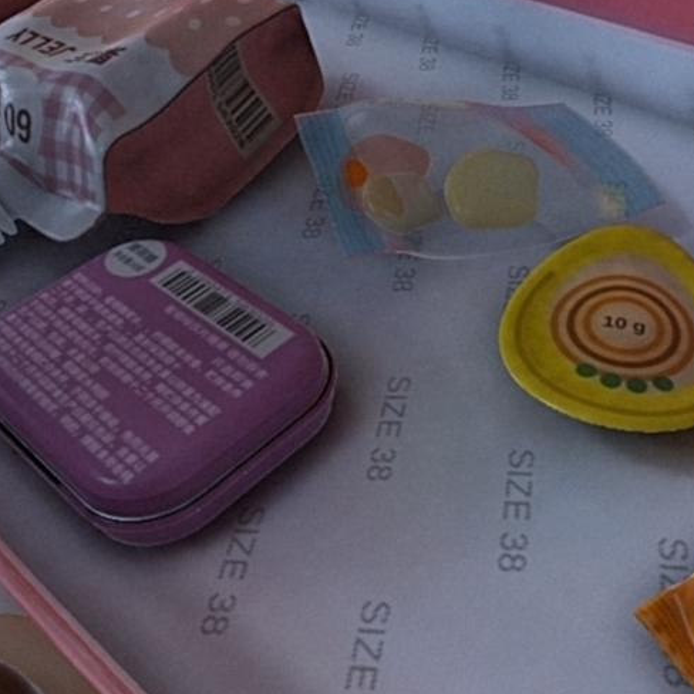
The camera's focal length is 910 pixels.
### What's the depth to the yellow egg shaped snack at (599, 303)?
0.151 m.

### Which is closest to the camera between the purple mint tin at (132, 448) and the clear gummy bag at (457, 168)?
The purple mint tin.

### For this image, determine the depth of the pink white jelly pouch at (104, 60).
0.189 m.

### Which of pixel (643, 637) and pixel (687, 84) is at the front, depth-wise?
Pixel (643, 637).

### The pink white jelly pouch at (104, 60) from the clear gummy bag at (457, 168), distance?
0.076 m.

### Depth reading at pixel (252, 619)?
0.133 m.

